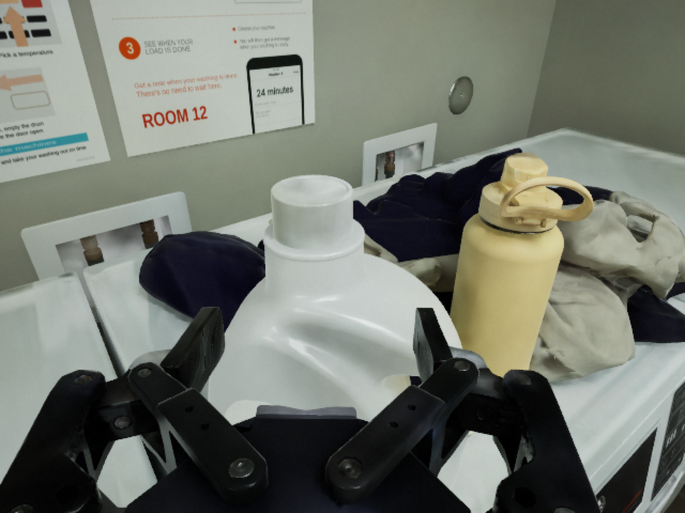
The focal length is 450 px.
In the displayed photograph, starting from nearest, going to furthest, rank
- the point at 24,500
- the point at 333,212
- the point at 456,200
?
the point at 24,500, the point at 333,212, the point at 456,200

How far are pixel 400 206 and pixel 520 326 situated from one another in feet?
1.273

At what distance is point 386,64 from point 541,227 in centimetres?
84.7

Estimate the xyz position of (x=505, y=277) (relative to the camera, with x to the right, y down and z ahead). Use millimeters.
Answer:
(145, 18, 401)

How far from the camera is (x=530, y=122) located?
1602mm

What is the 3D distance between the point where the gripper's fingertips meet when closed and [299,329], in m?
0.052

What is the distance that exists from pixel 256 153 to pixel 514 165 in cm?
68.3

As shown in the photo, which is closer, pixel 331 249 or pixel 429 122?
pixel 331 249

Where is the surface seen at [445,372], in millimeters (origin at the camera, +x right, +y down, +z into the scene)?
(34, 38, 147)

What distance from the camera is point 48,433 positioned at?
12.4 cm

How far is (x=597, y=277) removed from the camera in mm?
521

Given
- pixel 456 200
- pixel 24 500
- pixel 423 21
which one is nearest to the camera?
pixel 24 500

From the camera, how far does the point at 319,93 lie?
39.79 inches

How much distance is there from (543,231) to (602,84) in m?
1.272

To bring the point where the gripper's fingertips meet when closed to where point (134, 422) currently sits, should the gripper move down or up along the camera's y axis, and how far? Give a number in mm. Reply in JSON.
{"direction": "down", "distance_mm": 30}

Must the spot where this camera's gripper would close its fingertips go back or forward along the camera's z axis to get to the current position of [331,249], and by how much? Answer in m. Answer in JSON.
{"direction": "forward", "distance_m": 0.037}

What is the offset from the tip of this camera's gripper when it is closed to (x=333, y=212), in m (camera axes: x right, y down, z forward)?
(0.005, -0.047, 0.029)

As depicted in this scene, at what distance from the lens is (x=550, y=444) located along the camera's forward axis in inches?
4.76

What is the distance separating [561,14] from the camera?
1.409 metres

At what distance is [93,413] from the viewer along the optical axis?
142 millimetres

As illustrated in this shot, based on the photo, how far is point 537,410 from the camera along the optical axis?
0.132m

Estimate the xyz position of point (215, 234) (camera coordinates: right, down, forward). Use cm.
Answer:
(-18.3, -3.2, 65.3)

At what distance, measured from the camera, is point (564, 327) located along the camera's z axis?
0.472 m

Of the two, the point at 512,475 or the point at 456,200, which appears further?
the point at 456,200

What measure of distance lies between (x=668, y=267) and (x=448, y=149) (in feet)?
3.195

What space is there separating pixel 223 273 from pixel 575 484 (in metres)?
0.501

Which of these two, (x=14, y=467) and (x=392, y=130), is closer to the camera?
(x=14, y=467)
